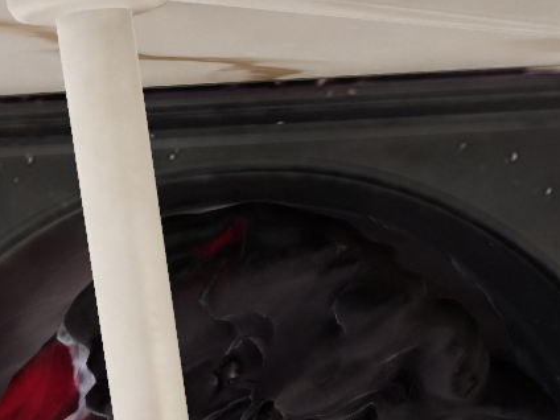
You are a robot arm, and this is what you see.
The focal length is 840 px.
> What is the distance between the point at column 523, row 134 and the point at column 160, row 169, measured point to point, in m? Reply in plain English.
Taking depth into account, the point at column 523, row 134 and the point at column 160, row 169 are 0.190 m apart.
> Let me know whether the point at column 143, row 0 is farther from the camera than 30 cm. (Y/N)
N.
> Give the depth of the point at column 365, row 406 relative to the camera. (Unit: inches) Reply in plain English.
The point at column 365, row 406 is at a depth of 19.0 in.
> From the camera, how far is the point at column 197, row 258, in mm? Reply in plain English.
Looking through the camera, the point at column 197, row 258 is about 491 mm away.
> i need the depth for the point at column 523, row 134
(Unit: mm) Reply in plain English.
In camera coordinates, the point at column 523, row 134 has a depth of 454 mm.
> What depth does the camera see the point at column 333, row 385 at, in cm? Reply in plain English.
Looking through the camera, the point at column 333, row 385 is about 46.3 cm away.
